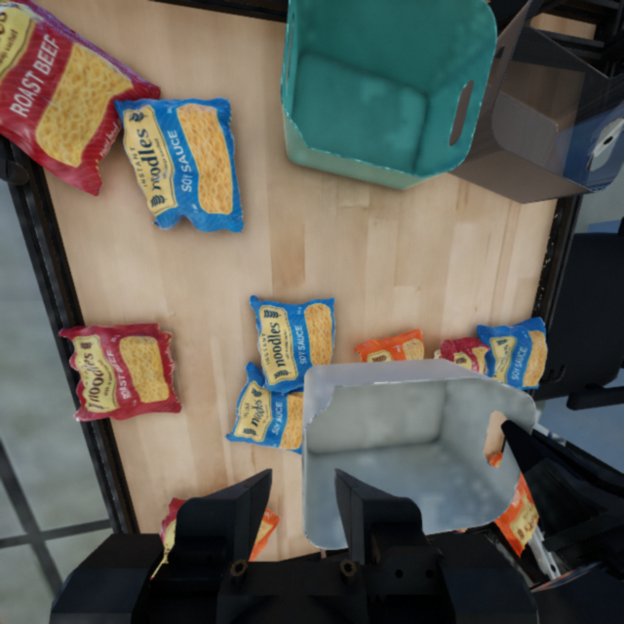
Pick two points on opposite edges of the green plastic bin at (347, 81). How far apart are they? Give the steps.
Actual size ≈ 20.6 cm
Opposite edges: (280, 95), (483, 95)
Apparent size = 483 − 280 = 203 px
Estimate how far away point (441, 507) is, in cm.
20.2
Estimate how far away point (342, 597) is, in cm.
6.5
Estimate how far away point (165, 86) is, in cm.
22.6
